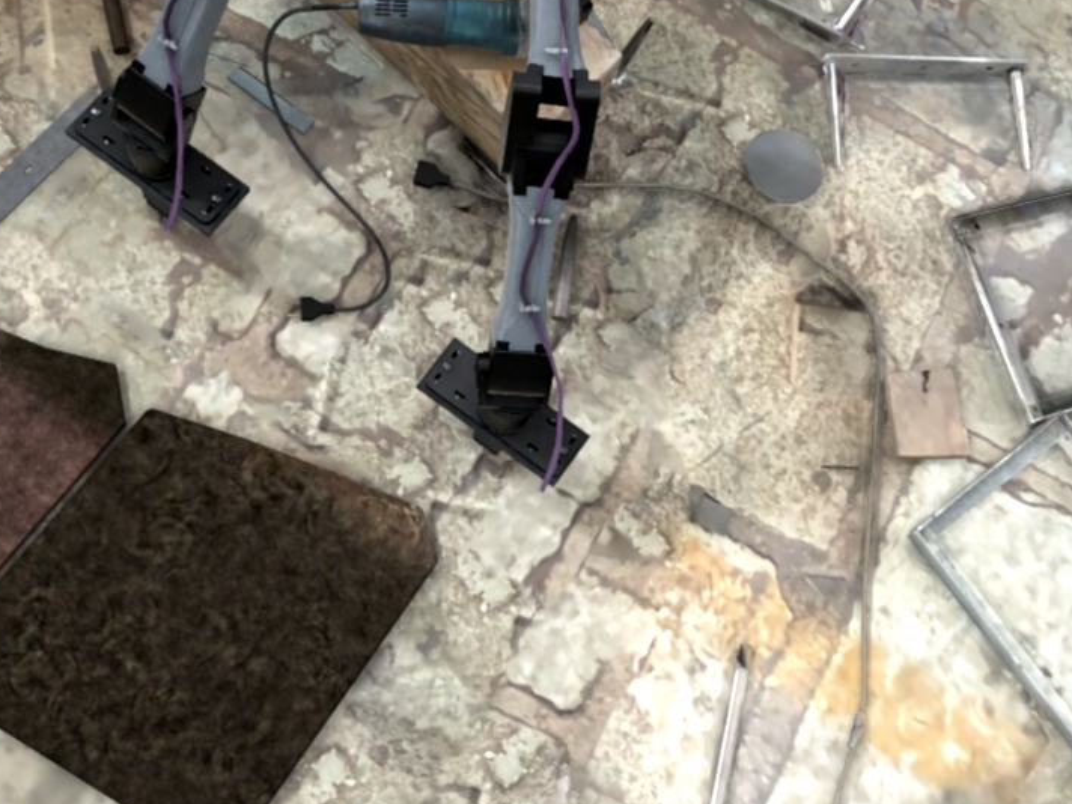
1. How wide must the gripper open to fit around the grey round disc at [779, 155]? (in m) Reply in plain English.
That'd be about 0.12 m.
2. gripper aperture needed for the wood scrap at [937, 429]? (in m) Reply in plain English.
0.11 m
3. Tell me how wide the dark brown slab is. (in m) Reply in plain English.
Maybe 0.41 m.
